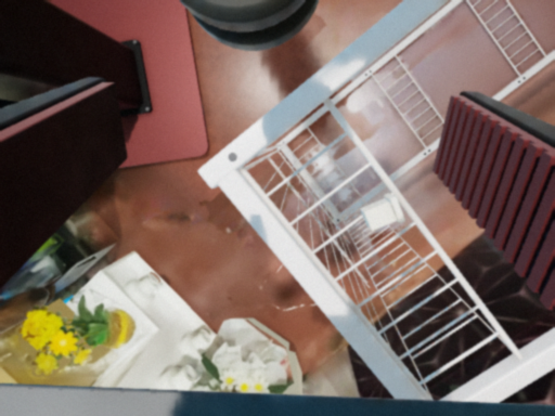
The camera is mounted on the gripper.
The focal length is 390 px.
[INFO] the yellow flower arrangement at (x=95, y=330) camera depth: 89 cm
[INFO] point (x=97, y=354) → the yellow flower arrangement at (x=95, y=330) length: 9 cm
[INFO] depth of point (x=452, y=177): 10 cm
[INFO] point (x=110, y=138) observed depth: 10 cm
[INFO] point (x=288, y=134) / point (x=110, y=138) distance: 99 cm
[INFO] point (x=93, y=4) ↔ point (x=170, y=371) distance: 97 cm
[INFO] true distance point (x=452, y=177) to point (x=46, y=109): 9 cm
